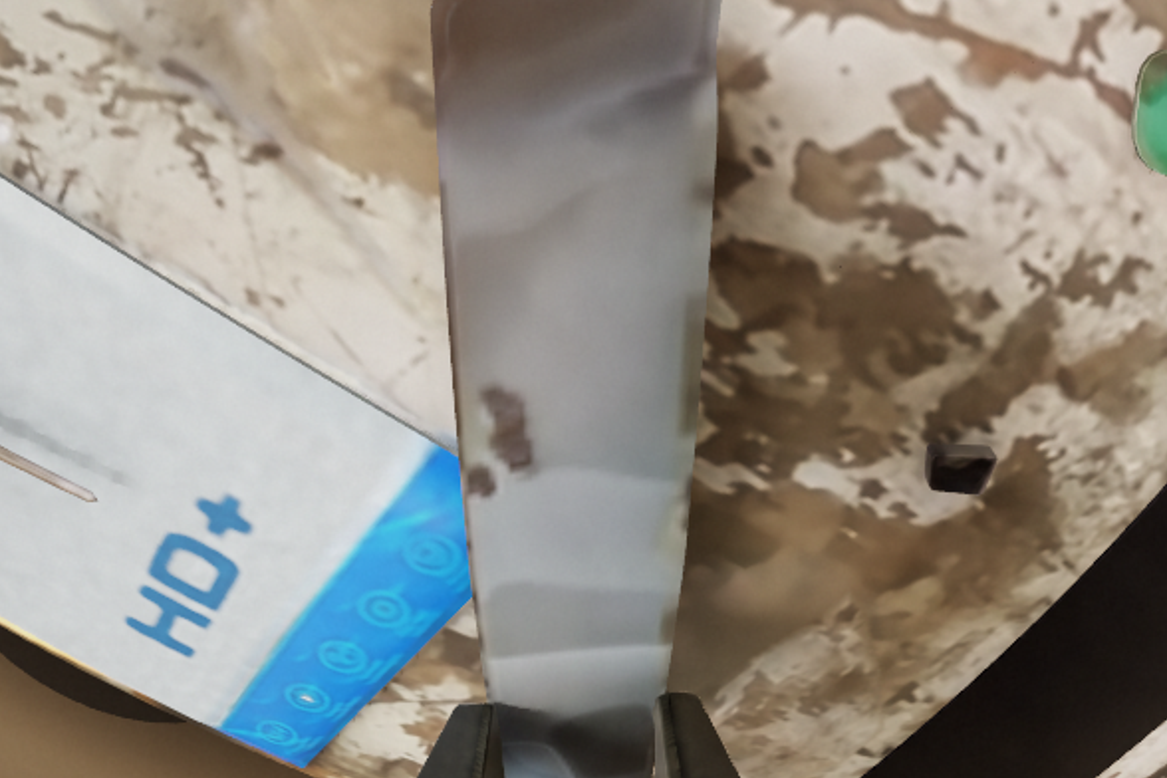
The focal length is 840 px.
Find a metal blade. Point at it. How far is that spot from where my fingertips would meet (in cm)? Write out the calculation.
Where the fingertips would meet: pixel (576, 725), depth ~ 10.1 cm
Metal blade: pixel (576, 437), depth ~ 7.6 cm
Ahead = object depth - fingertip depth = 7.6 - 10.1 = -2.5 cm
Right of the fingertips ~ 0.0 cm
Down from the fingertips ~ -3.6 cm
Total distance = sqrt(ahead**2 + right**2 + down**2) = sqrt((-2.5)**2 + 0.0**2 + (-3.6)**2) = 4.4 cm
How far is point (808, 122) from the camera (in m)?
0.091
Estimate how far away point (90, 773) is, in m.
1.501
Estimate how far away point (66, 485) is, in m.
0.105
